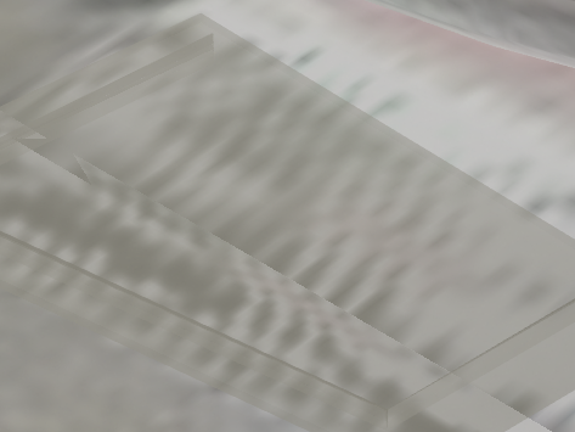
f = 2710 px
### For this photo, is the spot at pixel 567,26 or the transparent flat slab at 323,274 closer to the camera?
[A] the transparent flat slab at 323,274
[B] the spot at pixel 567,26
B

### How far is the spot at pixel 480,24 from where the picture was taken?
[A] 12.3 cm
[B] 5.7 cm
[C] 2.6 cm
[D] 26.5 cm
D

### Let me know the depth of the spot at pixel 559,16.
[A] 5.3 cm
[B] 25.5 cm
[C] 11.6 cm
B

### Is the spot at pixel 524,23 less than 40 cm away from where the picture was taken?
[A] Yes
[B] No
A

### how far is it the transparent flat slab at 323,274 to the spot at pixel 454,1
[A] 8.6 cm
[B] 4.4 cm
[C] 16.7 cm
B

